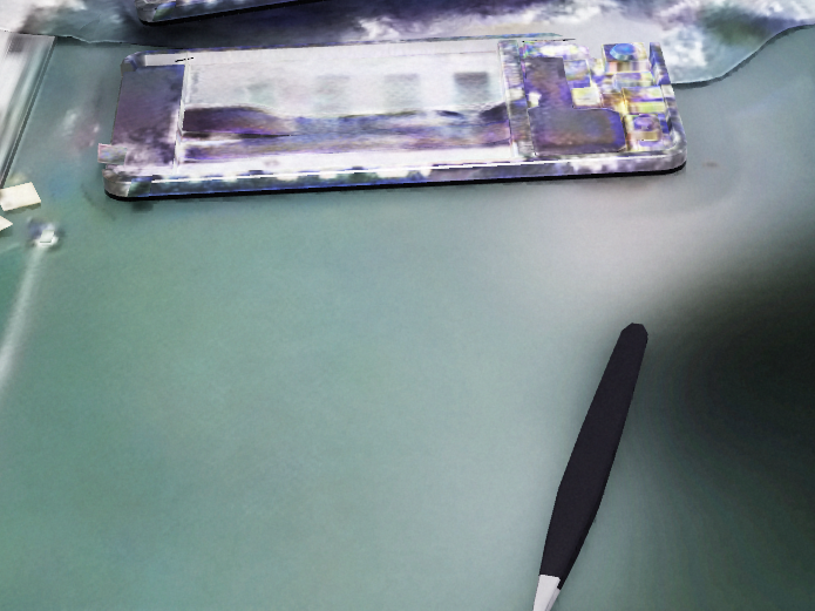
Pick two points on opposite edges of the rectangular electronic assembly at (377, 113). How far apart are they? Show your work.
Actual size ≈ 16.4 cm
Endpoints: (112, 127), (675, 99)
Apparent size = √((675 - 112)² + (127 - 99)²) = 564 px
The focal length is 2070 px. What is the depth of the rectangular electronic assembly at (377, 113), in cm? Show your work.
Distance = focal length · actual size / apparent size = 2070 · 16.4 / 564 = 60.2 cm
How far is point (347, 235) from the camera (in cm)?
56.1
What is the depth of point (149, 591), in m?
0.447
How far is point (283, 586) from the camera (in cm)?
44.8
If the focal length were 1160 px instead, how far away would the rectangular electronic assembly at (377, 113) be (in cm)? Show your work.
Distance = focal length · actual size / apparent size = 1160 · 16.4 / 564 = 33.7 cm
